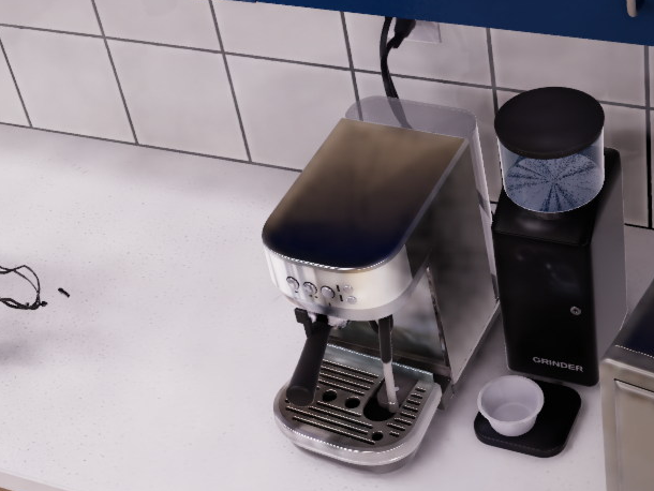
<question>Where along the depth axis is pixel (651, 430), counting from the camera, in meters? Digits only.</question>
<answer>1.5</answer>
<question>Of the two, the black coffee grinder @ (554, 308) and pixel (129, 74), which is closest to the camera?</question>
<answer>black coffee grinder @ (554, 308)</answer>
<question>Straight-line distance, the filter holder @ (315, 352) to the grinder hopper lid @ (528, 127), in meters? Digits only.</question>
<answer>0.3</answer>
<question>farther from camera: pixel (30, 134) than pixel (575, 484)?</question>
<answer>Yes.</answer>
